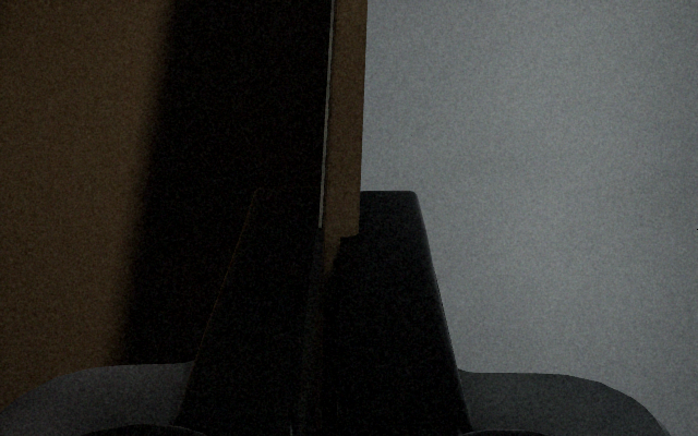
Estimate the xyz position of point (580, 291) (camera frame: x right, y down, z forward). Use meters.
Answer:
(0.058, 0.019, 0.196)

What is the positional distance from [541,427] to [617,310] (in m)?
0.16

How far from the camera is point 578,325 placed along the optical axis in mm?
193

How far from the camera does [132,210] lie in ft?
0.62

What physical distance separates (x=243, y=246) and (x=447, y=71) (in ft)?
0.54

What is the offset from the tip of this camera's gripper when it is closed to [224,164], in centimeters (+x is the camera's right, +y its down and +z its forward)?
(-3.0, -2.0, 11.5)

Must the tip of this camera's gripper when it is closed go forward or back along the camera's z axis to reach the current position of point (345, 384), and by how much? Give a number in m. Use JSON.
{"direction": "back", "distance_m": 0.034}

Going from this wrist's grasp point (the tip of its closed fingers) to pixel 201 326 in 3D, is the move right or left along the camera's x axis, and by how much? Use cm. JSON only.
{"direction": "left", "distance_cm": 3.3}

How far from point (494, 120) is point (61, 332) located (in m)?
0.12

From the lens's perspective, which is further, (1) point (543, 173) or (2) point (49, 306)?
(1) point (543, 173)

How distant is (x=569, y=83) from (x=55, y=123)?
0.450 ft

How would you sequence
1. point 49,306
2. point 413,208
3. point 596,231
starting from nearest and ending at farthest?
point 413,208 < point 49,306 < point 596,231

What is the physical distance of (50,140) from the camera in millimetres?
195

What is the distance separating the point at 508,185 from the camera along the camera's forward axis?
0.674 ft

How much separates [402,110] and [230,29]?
51 mm

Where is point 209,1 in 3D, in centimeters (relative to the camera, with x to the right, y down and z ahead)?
(-3.7, -5.8, 20.9)

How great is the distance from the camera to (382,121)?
0.690ft

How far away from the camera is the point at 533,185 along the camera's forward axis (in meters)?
0.21

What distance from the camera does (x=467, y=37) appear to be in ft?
0.72

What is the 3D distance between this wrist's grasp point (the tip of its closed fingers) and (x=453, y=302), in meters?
0.12

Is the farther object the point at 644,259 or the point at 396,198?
the point at 644,259

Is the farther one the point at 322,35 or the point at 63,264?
the point at 322,35

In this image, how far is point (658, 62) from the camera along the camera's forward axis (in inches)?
8.64

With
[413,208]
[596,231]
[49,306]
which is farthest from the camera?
[596,231]

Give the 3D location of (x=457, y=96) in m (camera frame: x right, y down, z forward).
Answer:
(0.030, -0.033, 0.214)

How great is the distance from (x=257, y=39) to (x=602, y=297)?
0.11m

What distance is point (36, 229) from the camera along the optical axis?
0.19m
